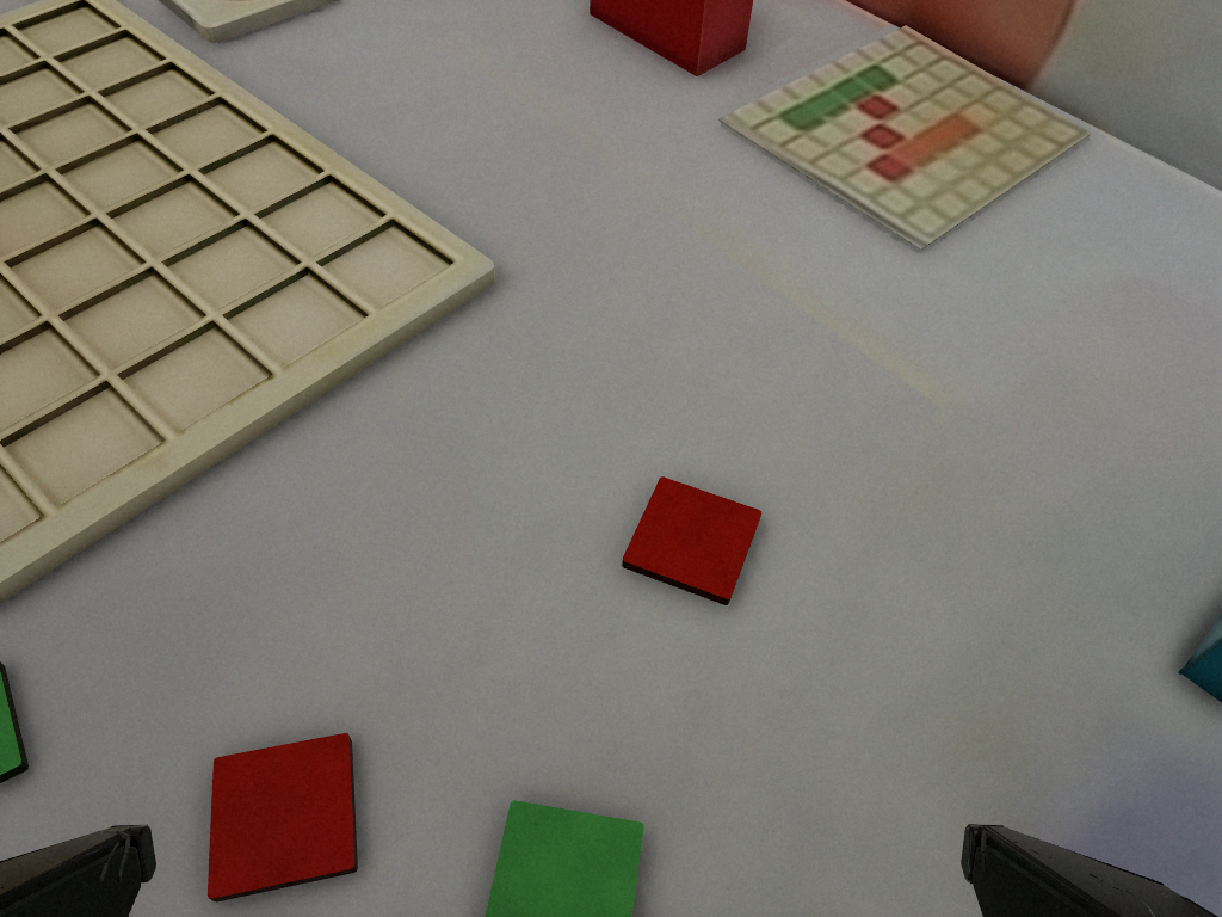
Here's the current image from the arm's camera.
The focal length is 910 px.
Give me the range from the camera to the small pattern card.
30.1 centimetres
Does the red tile at (x=300, y=820) surpass 6 centimetres in width?
nope
Report the depth value at the red tile at (x=300, y=820).
16.3 centimetres
